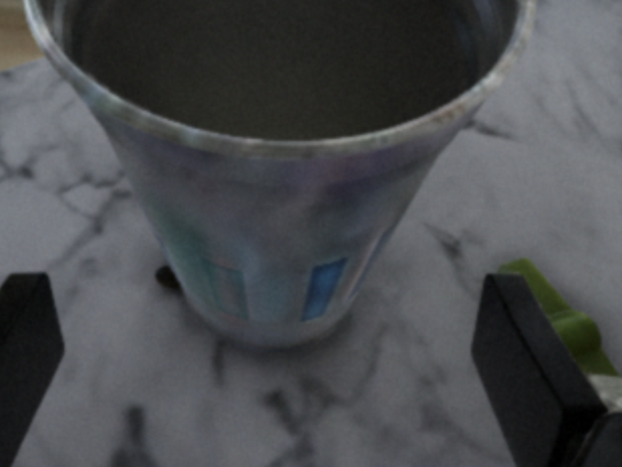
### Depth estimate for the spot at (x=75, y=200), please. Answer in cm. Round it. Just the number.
23

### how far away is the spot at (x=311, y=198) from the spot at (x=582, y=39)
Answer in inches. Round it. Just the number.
9

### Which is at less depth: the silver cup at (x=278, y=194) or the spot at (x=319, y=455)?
silver cup at (x=278, y=194)

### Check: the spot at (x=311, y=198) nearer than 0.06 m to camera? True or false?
False

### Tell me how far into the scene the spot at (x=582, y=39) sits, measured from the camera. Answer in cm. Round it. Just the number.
29

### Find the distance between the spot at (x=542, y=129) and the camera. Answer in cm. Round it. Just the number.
26

